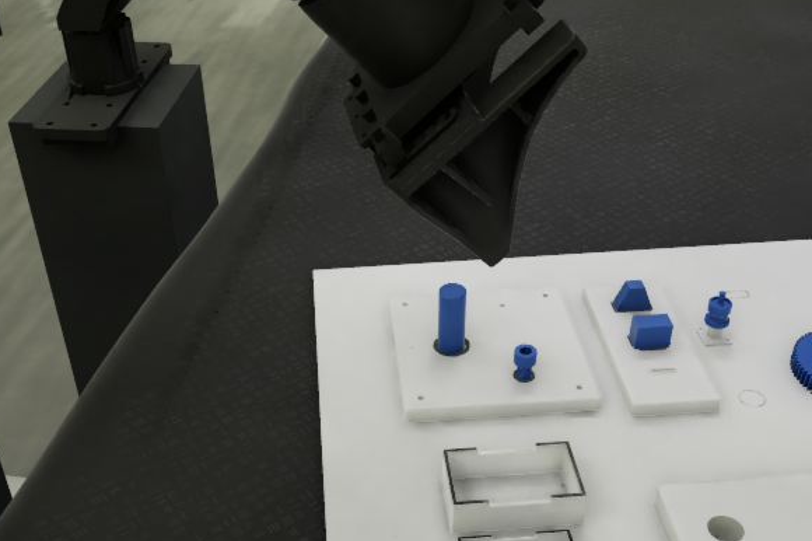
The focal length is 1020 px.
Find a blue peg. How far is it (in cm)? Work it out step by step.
Position in the image: (454, 337)
Edges: (452, 283), (452, 354)
Span in pixels = 354 - 283 = 71 px
Real span ~ 4.4 cm
Distance = focal length * real span / span in pixels = 1020 * 4.4 / 71 = 63.2 cm
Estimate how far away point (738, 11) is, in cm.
107.3
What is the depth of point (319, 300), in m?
0.67
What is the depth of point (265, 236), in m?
0.74
